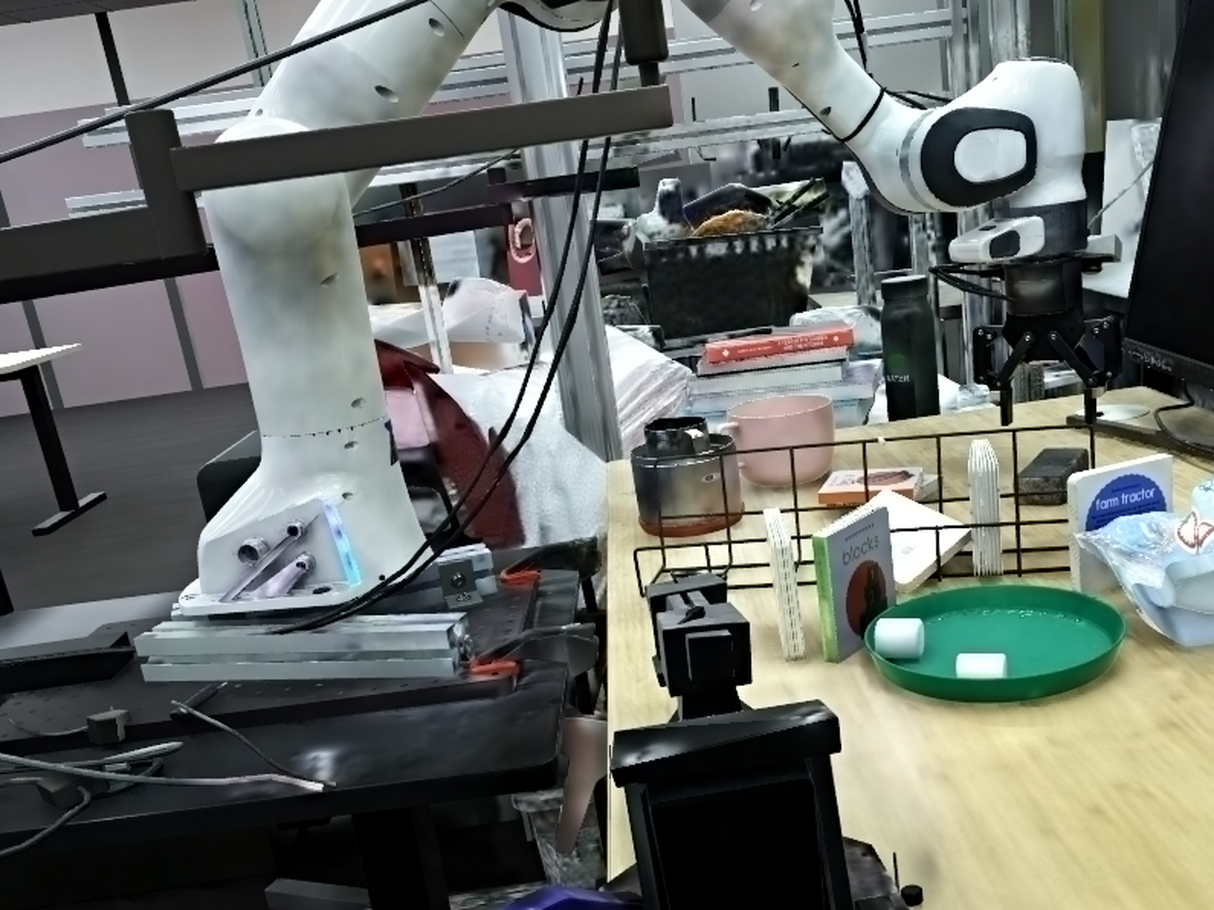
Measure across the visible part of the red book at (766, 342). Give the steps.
True span ≈ 22.4 cm
Opposite edges: (705, 350), (852, 331)
Apparent span = √((852 - 705)² + (350 - 331)²) = 148 px
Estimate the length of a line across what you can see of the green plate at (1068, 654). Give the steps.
True span ≈ 18.2 cm
Opposite edges: (866, 644), (1122, 644)
Apparent span = 1122 - 866 = 256 px
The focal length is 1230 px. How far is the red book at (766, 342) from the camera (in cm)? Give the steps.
Depth = focal length × true span / apparent span = 1230 × 22.4 / 148 = 186.2 cm
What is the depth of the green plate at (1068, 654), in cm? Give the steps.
Depth = focal length × true span / apparent span = 1230 × 18.2 / 256 = 87.4 cm
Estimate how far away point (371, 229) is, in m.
1.506
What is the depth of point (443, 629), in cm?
100.3
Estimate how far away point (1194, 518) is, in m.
0.909
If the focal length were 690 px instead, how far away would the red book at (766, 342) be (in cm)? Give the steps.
Depth = focal length × true span / apparent span = 690 × 22.4 / 148 = 104.4 cm
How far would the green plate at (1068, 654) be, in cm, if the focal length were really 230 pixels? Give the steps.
Depth = focal length × true span / apparent span = 230 × 18.2 / 256 = 16.4 cm
